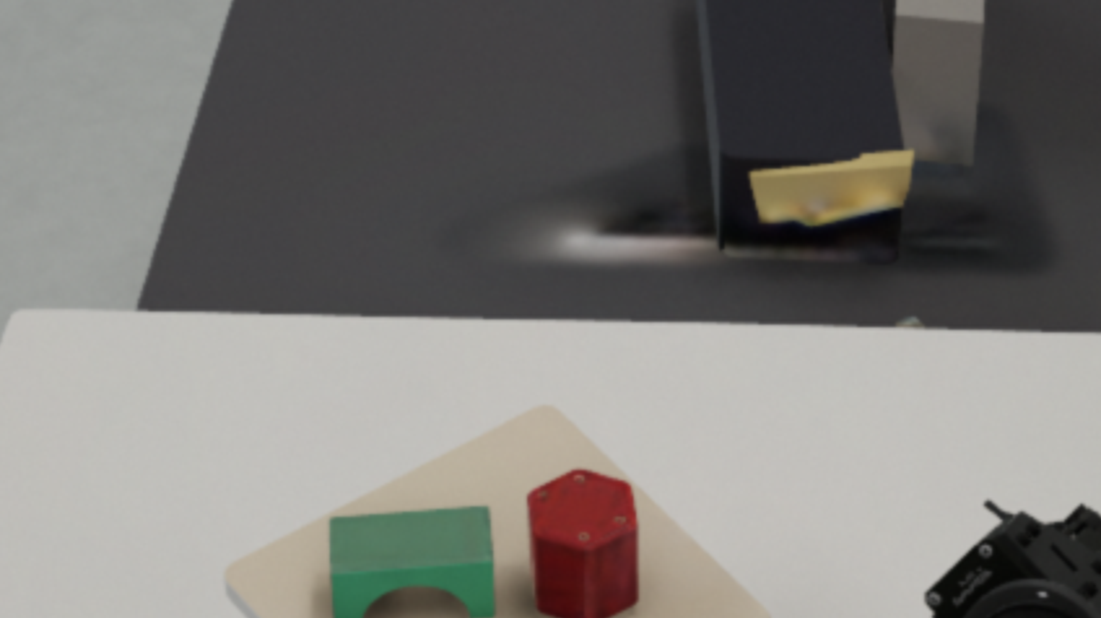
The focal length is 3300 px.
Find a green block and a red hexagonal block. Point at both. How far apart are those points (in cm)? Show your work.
Green block: at (393, 536), depth ≈ 120.2 cm
Red hexagonal block: at (575, 580), depth ≈ 119.0 cm
Gap across the image ≈ 6.8 cm
Depth gap = 120.2 − 119.0 = 1.2 cm
Total distance = √(gap across the image² + depth gap²) = √(6.8² + 1.2²) = 6.9 cm
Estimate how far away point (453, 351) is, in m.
1.48
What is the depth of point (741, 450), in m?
1.43
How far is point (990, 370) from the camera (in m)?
1.46
